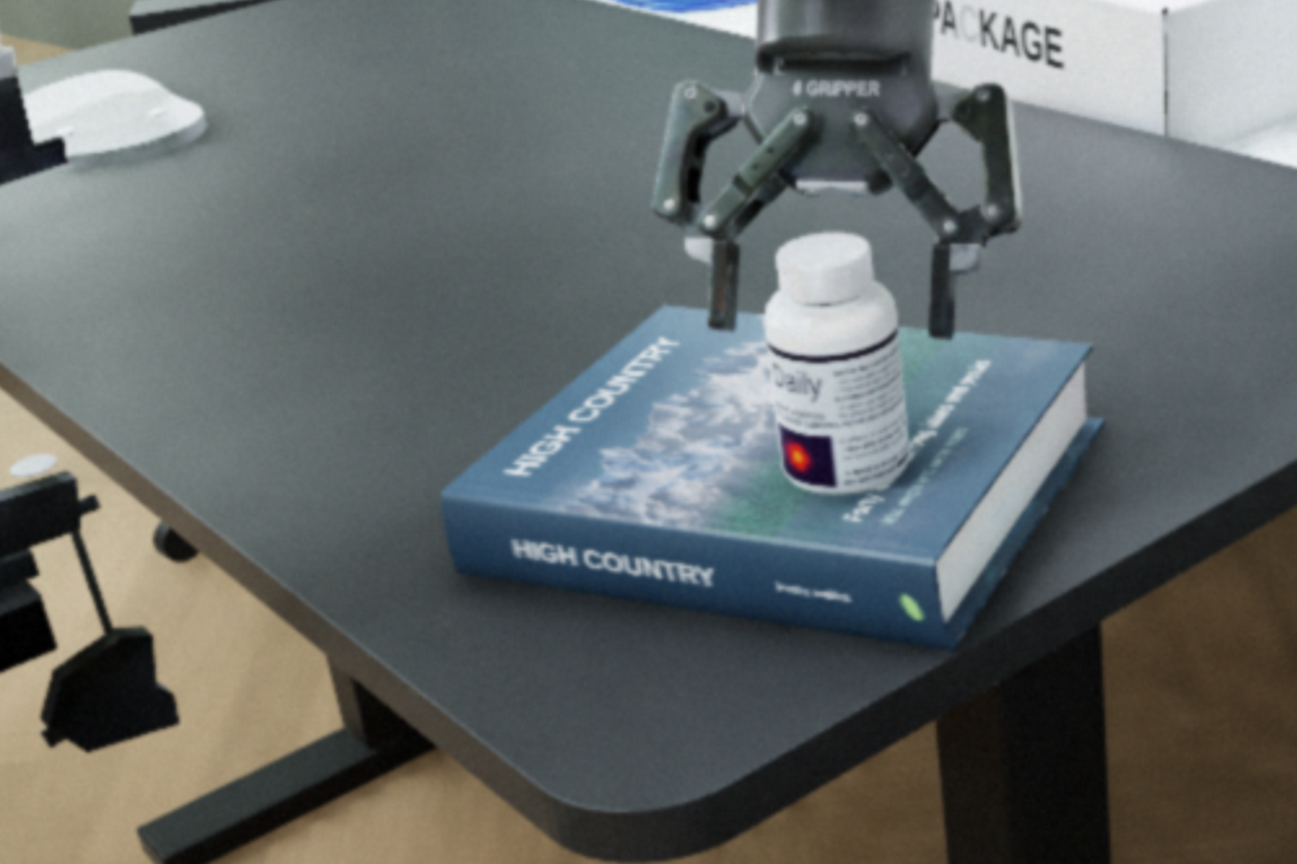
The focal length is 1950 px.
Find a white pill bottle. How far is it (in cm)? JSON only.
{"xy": [808, 343], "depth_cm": 78.9}
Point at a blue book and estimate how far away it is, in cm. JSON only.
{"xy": [683, 499], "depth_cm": 83.4}
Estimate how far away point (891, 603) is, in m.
0.783
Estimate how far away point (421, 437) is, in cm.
101.7
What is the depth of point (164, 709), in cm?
95.3
